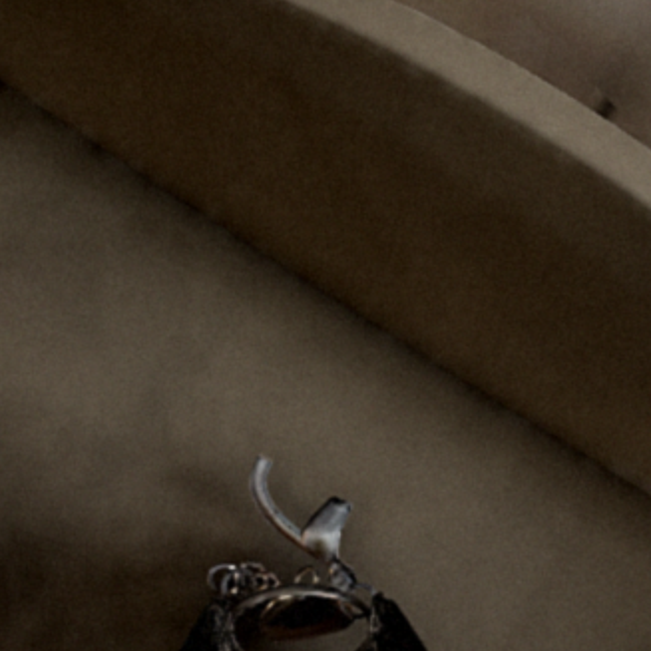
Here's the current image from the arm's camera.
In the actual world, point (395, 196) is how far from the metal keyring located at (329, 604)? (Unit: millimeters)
I'd say 88 millimeters.
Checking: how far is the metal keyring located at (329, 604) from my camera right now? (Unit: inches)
Roughly 4.4 inches from the viewpoint.
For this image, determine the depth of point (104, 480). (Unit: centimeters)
It's about 13.8 centimeters away.
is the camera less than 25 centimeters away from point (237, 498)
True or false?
True.
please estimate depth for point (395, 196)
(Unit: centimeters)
About 9.0 centimeters.
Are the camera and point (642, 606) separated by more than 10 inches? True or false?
False.
